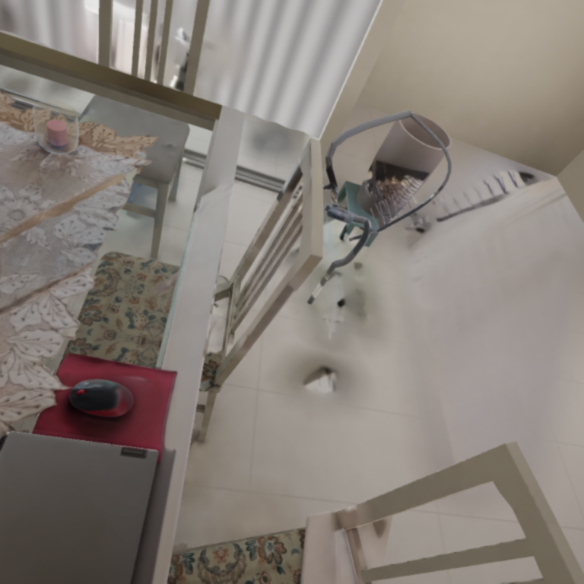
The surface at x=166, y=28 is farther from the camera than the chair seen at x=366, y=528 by 54.8 centimetres.
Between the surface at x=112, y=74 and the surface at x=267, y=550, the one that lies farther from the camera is the surface at x=112, y=74.
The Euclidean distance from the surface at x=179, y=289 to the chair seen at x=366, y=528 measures 77.6 centimetres.
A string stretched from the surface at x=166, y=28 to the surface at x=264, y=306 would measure 131.9 centimetres.
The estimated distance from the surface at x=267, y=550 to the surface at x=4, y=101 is 137.6 centimetres.
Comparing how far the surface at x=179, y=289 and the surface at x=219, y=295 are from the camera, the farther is the surface at x=219, y=295.
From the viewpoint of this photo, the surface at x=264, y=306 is 97.3 centimetres away.
